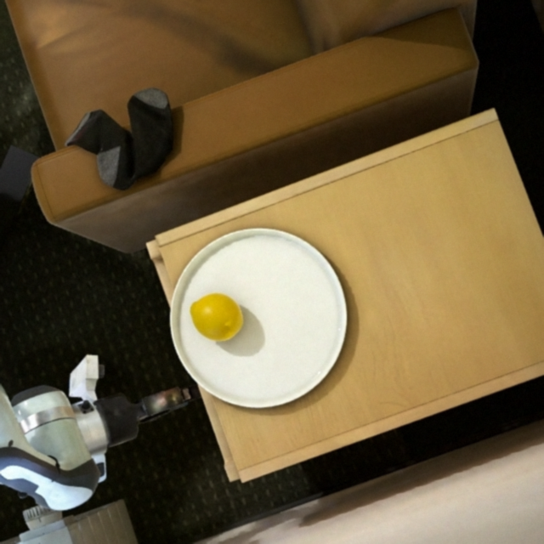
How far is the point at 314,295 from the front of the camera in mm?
2202

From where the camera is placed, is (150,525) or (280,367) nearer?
(280,367)

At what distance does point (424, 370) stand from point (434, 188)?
0.27m

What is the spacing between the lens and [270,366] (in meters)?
2.20

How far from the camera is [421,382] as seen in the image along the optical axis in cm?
218.2

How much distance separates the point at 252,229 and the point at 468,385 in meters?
0.39

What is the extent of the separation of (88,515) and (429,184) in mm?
830

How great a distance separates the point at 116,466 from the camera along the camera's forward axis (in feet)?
9.69

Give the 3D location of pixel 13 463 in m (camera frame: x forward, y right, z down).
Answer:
(1.973, -0.344, 0.255)

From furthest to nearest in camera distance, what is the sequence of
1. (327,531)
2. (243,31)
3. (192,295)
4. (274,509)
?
1. (274,509)
2. (243,31)
3. (192,295)
4. (327,531)

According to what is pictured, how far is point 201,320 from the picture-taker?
2.16 metres

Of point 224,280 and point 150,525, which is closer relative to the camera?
point 224,280

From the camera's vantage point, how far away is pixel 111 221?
2474 millimetres

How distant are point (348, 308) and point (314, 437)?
19.8 centimetres

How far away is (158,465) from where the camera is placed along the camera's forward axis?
2.94 meters

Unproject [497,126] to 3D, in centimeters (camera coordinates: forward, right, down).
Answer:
(219.0, 33.3, -21.5)

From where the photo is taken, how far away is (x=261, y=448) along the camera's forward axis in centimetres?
220.5
